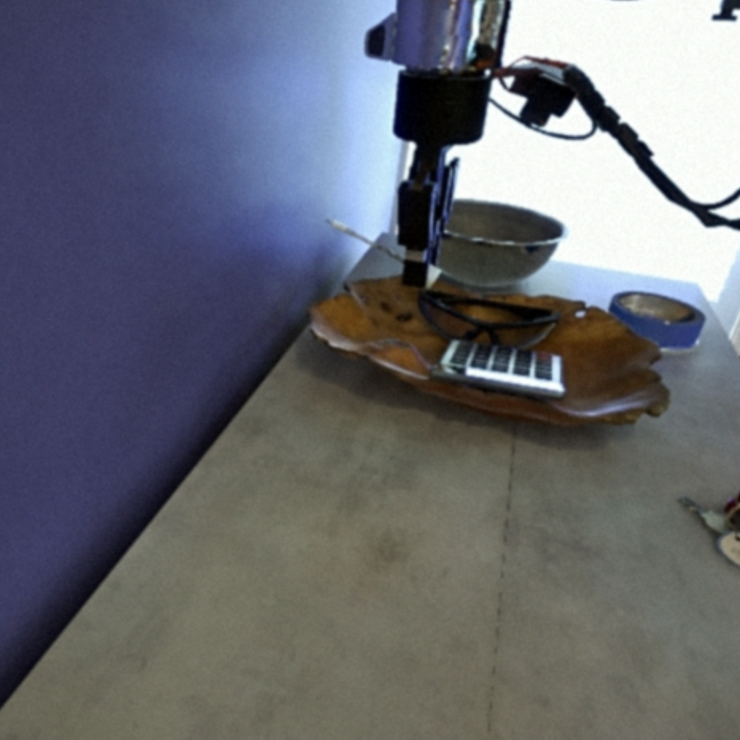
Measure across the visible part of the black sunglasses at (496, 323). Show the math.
Real size ≈ 12.6 cm
Edge pixels: (420, 311), (550, 333)
Size in pixels = √((550 - 420)² + (333 - 311)²) = 132 px
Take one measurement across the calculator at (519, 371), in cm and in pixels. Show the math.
Real size ≈ 10.3 cm
Edge pixels: (440, 357), (563, 379)
Size in pixels = √((563 - 440)² + (379 - 357)²) = 125 px
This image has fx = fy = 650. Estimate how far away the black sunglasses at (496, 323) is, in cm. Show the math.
Depth = focal length × real size / size in pixels = 650 × 12.6 / 132 = 62.0 cm
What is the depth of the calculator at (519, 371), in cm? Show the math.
Depth = focal length × real size / size in pixels = 650 × 10.3 / 125 = 53.6 cm
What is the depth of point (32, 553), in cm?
33.0
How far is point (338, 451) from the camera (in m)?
0.513
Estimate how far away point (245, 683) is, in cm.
33.4
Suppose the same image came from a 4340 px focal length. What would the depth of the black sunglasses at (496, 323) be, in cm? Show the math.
Depth = focal length × real size / size in pixels = 4340 × 12.6 / 132 = 414.3 cm
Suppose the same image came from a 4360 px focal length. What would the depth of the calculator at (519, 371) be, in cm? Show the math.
Depth = focal length × real size / size in pixels = 4360 × 10.3 / 125 = 359.3 cm
